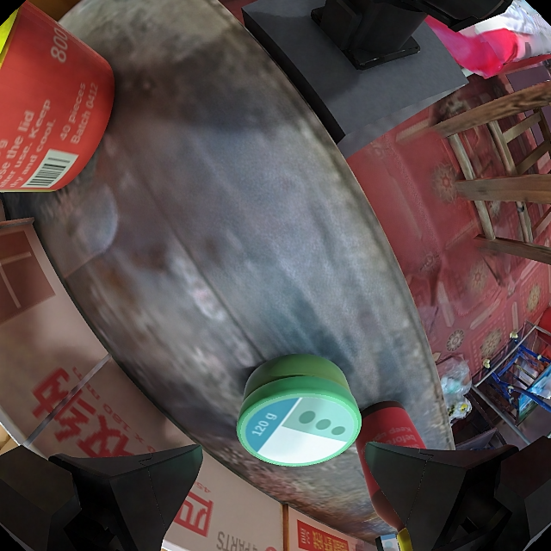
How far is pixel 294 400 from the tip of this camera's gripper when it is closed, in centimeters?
3.9

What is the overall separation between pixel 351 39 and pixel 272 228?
14.3 centimetres

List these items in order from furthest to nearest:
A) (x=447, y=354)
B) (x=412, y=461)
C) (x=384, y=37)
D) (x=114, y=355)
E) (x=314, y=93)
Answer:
(x=447, y=354) > (x=114, y=355) > (x=314, y=93) > (x=384, y=37) > (x=412, y=461)

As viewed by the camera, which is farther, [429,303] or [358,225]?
[429,303]

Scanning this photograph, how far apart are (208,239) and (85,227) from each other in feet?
0.359

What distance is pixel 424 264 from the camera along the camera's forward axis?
3.176 ft

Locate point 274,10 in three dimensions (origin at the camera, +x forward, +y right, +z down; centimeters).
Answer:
(12.1, -0.1, -20.3)

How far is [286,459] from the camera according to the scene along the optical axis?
0.533 ft

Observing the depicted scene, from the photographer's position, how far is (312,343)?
186 mm

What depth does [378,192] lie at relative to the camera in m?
0.888

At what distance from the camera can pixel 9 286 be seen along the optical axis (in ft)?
0.392

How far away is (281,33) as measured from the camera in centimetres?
12.8

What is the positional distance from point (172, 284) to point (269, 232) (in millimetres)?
80

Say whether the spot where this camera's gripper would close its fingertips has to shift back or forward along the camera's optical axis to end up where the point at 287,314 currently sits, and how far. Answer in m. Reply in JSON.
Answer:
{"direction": "forward", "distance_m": 0.070}

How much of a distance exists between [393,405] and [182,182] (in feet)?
0.813

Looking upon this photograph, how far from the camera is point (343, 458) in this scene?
0.227 metres

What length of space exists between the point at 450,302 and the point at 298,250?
47.03 inches

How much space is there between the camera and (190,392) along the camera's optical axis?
7.95 inches

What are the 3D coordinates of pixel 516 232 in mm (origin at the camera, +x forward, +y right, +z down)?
(957, 1329, -235)

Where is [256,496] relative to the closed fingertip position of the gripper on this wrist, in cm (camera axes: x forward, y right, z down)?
(12.2, -2.9, 17.9)

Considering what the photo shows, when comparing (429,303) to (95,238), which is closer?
(95,238)

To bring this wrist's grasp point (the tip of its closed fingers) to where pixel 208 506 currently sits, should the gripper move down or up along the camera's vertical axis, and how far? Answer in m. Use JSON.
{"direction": "down", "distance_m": 0.130}

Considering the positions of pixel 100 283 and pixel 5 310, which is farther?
pixel 100 283

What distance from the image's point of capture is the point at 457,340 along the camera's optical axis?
42.53 inches

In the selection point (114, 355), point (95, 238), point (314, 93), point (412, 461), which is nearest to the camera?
point (412, 461)

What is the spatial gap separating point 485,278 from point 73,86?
4.989 ft

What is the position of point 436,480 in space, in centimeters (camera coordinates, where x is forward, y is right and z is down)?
(5.4, 5.4, 6.9)
